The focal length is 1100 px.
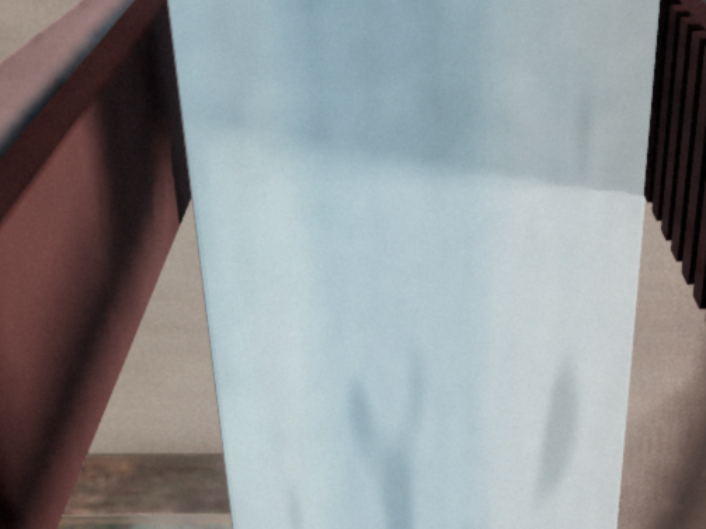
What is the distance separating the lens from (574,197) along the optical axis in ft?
0.340

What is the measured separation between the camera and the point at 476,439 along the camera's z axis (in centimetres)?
11.5

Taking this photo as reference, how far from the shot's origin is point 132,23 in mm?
93

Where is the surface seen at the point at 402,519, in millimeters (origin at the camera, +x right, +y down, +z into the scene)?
(5, 28, 119)

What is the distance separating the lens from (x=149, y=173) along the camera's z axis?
9.1 cm

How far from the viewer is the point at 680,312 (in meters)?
0.260

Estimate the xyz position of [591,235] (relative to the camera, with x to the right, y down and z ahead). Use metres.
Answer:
(0.023, -0.003, 0.106)

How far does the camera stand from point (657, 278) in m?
0.254

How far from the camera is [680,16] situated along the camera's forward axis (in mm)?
90

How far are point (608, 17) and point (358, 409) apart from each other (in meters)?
0.045

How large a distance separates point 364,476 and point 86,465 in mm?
153

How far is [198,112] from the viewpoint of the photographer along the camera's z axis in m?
0.096

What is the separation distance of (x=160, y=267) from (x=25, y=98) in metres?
0.024

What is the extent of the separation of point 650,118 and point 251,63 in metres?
0.037

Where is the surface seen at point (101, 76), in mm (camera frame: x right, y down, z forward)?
(-18, -13, 80)

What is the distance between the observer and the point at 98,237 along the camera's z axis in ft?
0.249
